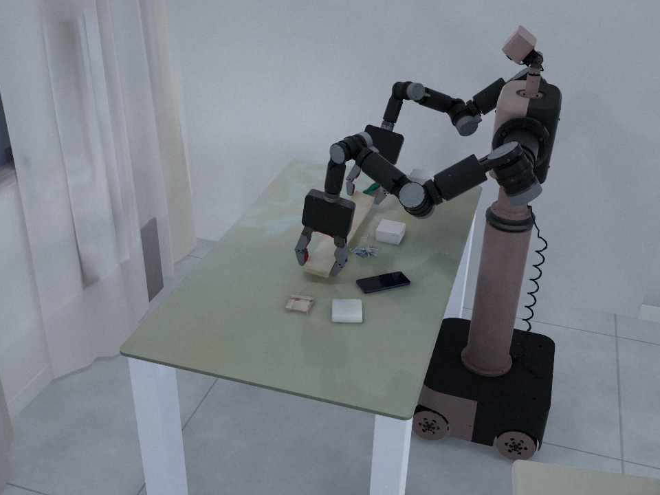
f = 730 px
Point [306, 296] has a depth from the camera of 7.2 ft.
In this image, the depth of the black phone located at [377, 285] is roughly 7.4 ft.
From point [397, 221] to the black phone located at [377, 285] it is 1.2 ft.
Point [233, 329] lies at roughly 6.8 ft from the camera.
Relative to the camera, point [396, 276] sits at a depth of 7.6 ft.
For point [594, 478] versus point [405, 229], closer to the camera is point [594, 478].
